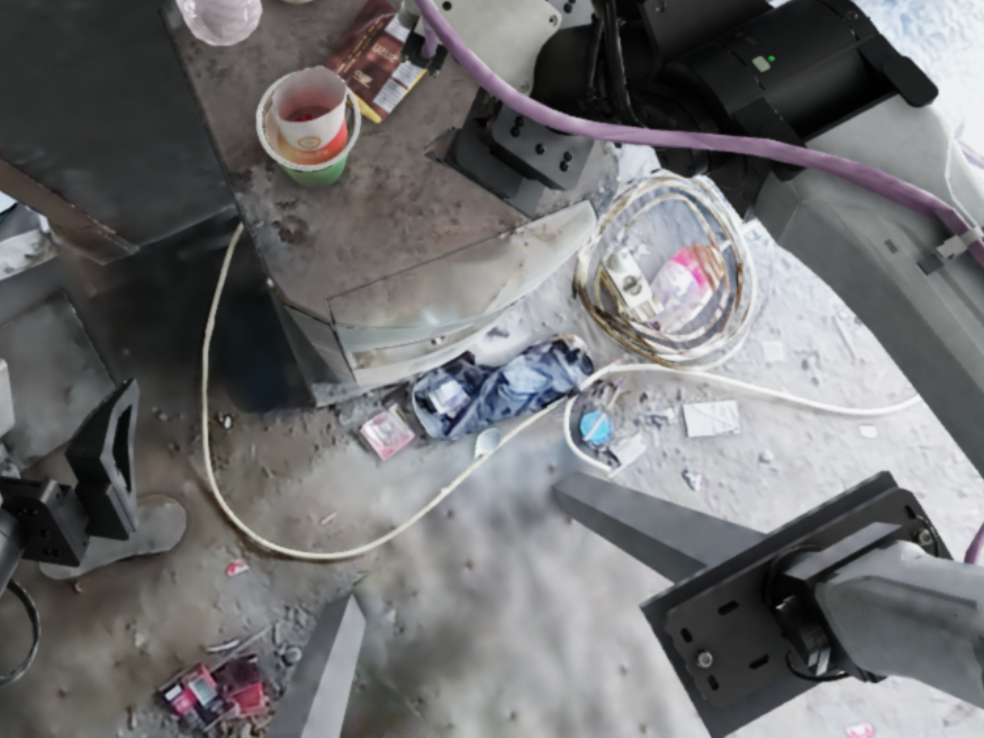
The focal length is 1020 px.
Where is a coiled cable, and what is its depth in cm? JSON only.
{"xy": [576, 293], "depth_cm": 181.2}
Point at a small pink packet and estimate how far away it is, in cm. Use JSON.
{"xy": [391, 425], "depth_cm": 184.0}
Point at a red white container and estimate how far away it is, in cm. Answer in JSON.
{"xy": [298, 135], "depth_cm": 70.4}
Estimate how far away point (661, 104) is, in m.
0.404
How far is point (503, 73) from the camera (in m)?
0.520
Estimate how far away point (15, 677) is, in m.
0.523
